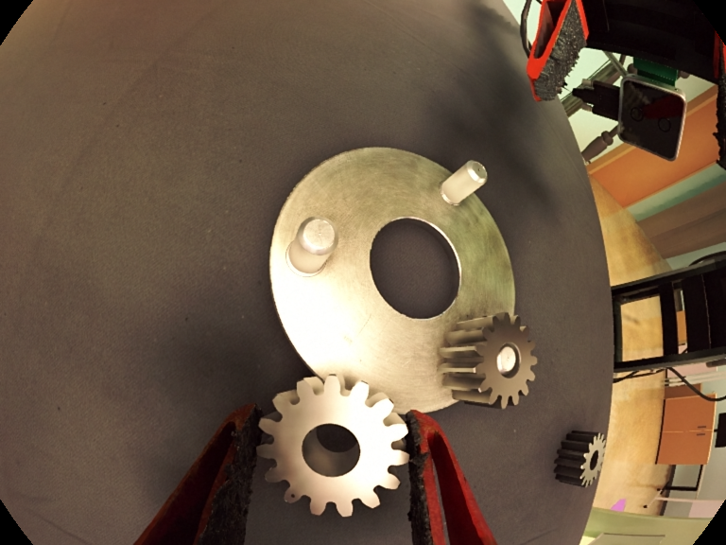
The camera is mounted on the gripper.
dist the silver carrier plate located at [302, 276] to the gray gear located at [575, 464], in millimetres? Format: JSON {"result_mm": 214}
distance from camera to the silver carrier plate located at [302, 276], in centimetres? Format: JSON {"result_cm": 12}
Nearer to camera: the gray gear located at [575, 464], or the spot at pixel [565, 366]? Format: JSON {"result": "gray gear located at [575, 464]"}
